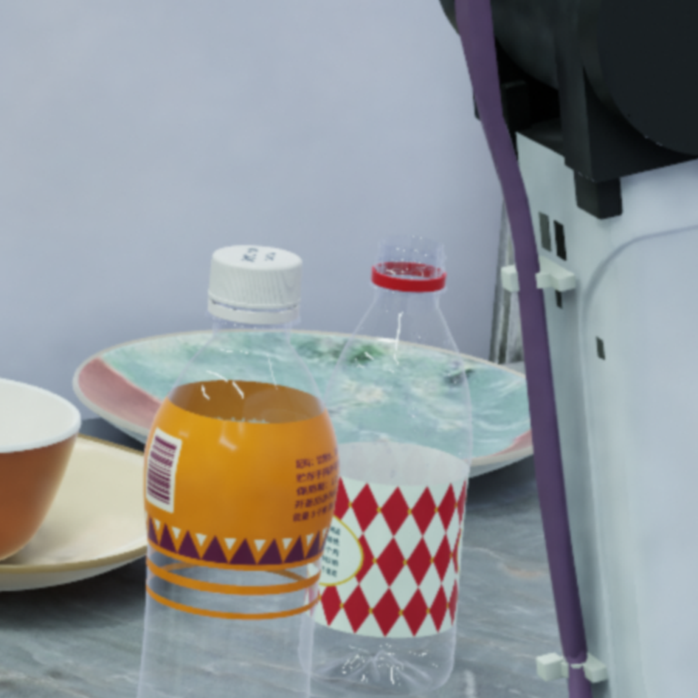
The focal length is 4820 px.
Relative to the orange drink bottle at (210, 515), how far back does point (489, 241) sit? Answer: The camera's distance to point (489, 241) is greater than its distance to the orange drink bottle at (210, 515) by 0.85 meters.
Relative to point (666, 649), how far back does point (13, 328) sit? Answer: The camera's distance to point (13, 328) is greater than its distance to point (666, 649) by 1.05 meters.
Relative to point (642, 225), how far back does point (53, 231) sit? Answer: The camera's distance to point (53, 231) is greater than its distance to point (642, 225) by 1.10 meters.
Relative to point (625, 267), how far back does point (351, 16) sit? Answer: The camera's distance to point (351, 16) is greater than its distance to point (625, 267) by 1.18 meters.
Estimate the true distance between point (351, 16) and the orange drink bottle at (210, 515). Answer: A string stretched from point (351, 16) to the orange drink bottle at (210, 515) would measure 0.79 meters.
What's the 3D distance point (625, 267) to point (489, 241)? Answer: The real-world distance between point (625, 267) and point (489, 241) is approximately 1.27 meters.
